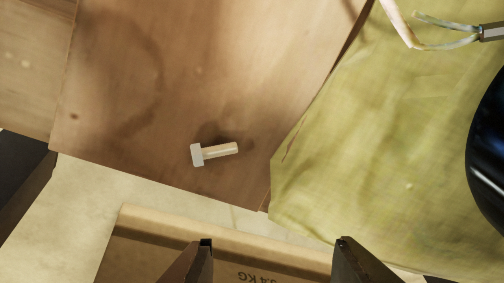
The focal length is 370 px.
Estimate the distance between the fingertips and the short bolt at column 197, row 152. Measure in millimetres.
=> Measured at the fingertips, my distance to the short bolt at column 197, row 152 is 63 mm.
How far must the end effector travel sideways and vertically to aim directly at the point at column 482, row 35? Measure in millimetres.
=> Lining the jaws up with the point at column 482, row 35 requires a translation of 63 mm right and 50 mm up.
How much do I need to move up or down, in my own frame, to center the gripper on the point at column 467, row 122? Measure in millimetres.
=> The end-effector-frame vertical offset from the gripper line to the point at column 467, row 122 comes out to 5 mm up.
Self-check: in my camera frame, up or down to aim at the point at column 356, row 66?
=> In image space, the end effector points at the point at column 356, row 66 after moving up.
Along the approach direction, how far is the point at column 467, row 122 past the fingertips? Measure in millimetres.
=> Looking down the gripper's axis, the fingertips are behind the point at column 467, row 122 by 74 mm.
Along the line the hand is pointing, how far ahead of the fingertips does the point at column 482, row 35 lie? Measure in millimetres.
=> The axial distance from the jaws to the point at column 482, row 35 is 40 mm.
So how far away from us is the point at column 356, row 66 in this picture? Measure in millimetres.
=> The point at column 356, row 66 has a depth from the camera of 159 mm.
